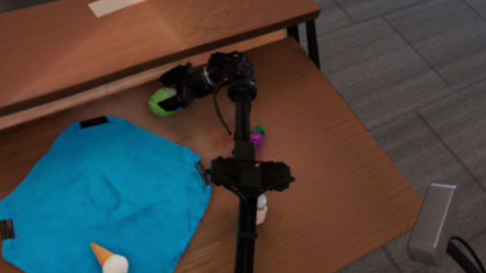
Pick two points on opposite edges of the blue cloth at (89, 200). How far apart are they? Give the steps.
Real size ≈ 29.5 cm
Endpoints: (31, 169), (183, 252)
Size in pixels = √((183 − 31)² + (252 − 169)²) = 173 px
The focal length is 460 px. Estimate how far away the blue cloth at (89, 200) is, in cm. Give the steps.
Distance from the camera = focal length × real size ÷ size in pixels = 460 × 29.5 ÷ 173 = 78.4 cm
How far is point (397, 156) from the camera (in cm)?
175.1
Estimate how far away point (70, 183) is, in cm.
77.9
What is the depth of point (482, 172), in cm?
175.2
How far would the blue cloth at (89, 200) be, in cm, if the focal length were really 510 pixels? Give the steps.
Distance from the camera = focal length × real size ÷ size in pixels = 510 × 29.5 ÷ 173 = 87.0 cm
